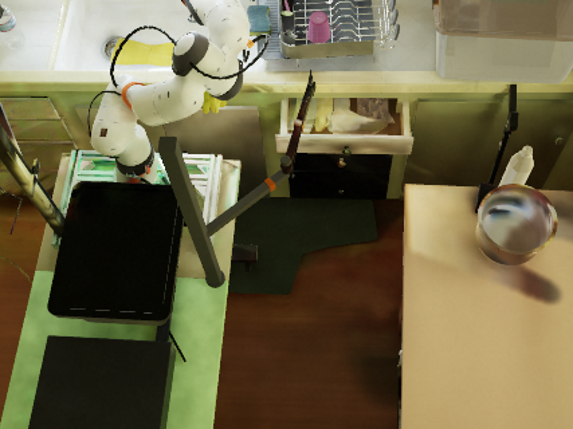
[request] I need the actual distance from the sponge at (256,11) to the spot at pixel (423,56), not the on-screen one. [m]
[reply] 0.58 metres or so.
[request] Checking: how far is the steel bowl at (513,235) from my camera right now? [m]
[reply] Looks like 2.23 metres.
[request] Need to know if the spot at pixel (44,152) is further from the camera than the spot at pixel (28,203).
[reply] No
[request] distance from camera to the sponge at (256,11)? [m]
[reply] 2.58 metres, roughly.
